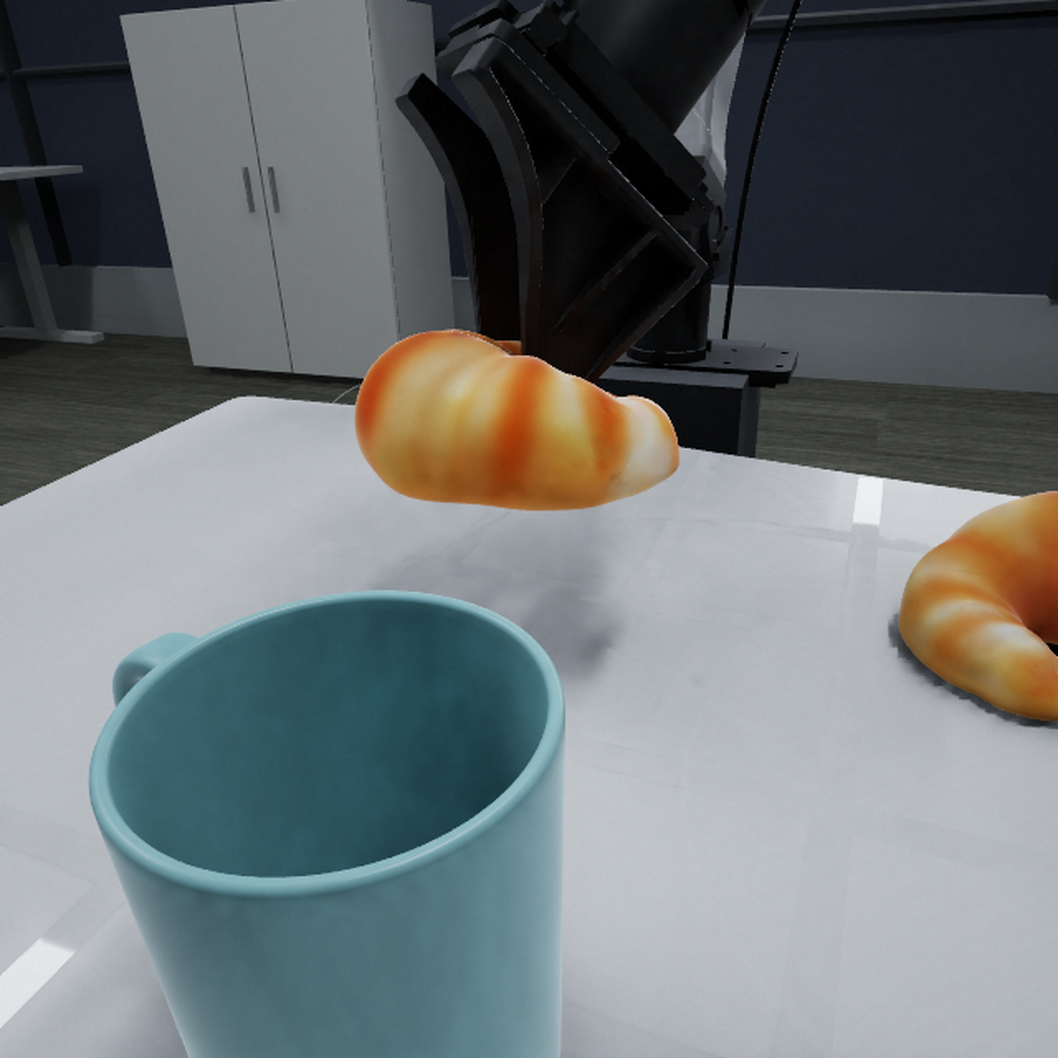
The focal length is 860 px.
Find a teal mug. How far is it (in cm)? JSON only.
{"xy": [339, 834], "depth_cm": 19.9}
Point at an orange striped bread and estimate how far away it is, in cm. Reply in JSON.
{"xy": [471, 414], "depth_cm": 25.6}
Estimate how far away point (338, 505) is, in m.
0.46
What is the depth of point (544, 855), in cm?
13.7
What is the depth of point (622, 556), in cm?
39.5
